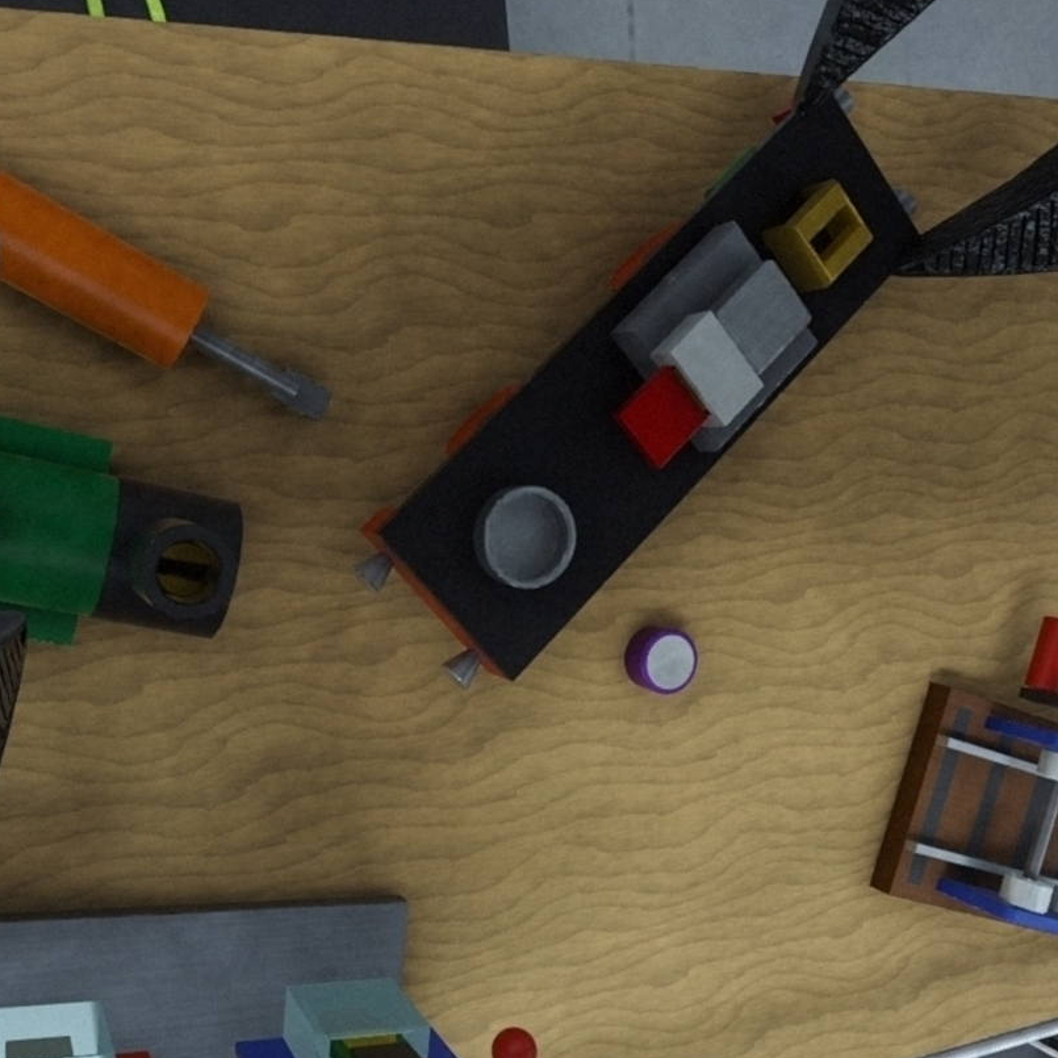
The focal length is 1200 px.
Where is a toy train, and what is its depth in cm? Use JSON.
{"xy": [552, 535], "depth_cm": 27.6}
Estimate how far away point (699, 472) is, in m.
0.29
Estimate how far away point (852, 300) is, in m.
0.30
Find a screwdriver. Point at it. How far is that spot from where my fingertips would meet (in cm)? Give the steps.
Where the fingertips would meet: pixel (1, 445), depth ~ 19.8 cm
Screwdriver: pixel (72, 279), depth ~ 25.0 cm
Forward = object depth - fingertip depth = 25.0 - 19.8 = 5.2 cm
Right of the fingertips ~ -0.4 cm
Down from the fingertips ~ -4.1 cm
Distance = sqrt(forward**2 + right**2 + down**2) = sqrt(5.2**2 + (-0.4)**2 + (-4.1)**2) = 6.6 cm
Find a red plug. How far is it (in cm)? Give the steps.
Pixel: (653, 430)
Edge pixels: (637, 389), (687, 439)
Size in the image = sqrt((687 - 637)**2 + (439 - 389)**2) = 71 px
Real size ~ 1.6 cm
Depth = focal length * real size / size in the image = 1200 * 1.6 / 71 = 27.0 cm
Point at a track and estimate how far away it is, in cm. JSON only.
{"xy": [994, 840], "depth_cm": 37.7}
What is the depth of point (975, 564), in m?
0.38
